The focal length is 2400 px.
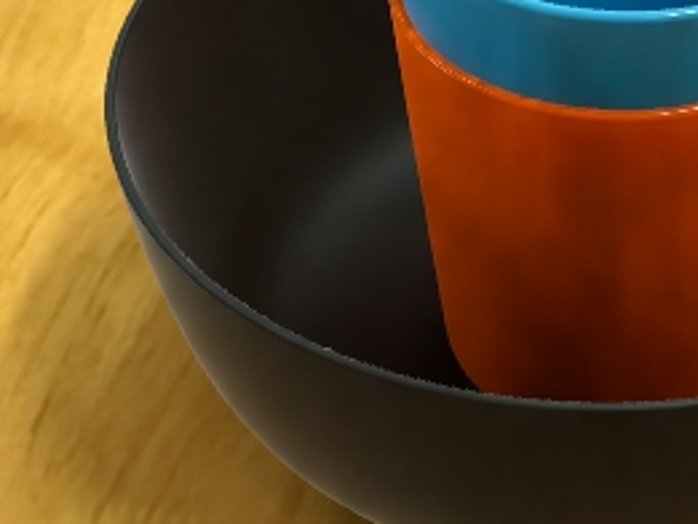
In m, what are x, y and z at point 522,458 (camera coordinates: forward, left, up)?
(0.369, -0.027, -0.030)

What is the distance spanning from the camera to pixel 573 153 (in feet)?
1.252

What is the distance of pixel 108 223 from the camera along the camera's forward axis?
0.496m

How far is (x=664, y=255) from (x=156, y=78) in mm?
106

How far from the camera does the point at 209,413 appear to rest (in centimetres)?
45.4

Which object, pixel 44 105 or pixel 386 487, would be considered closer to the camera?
pixel 386 487

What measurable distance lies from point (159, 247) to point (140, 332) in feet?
0.270

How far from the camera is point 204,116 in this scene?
465 millimetres

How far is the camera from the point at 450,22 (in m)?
0.379

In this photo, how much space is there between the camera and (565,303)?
40.8cm

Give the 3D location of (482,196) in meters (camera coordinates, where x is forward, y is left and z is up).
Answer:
(0.399, -0.022, 0.011)

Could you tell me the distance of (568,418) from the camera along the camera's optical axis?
1.177 feet

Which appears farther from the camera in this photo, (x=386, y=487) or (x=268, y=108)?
(x=268, y=108)

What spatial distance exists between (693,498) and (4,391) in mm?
147

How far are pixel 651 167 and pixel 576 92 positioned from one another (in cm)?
1.9

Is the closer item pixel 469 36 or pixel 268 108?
pixel 469 36

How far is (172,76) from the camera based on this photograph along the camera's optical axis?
453 mm
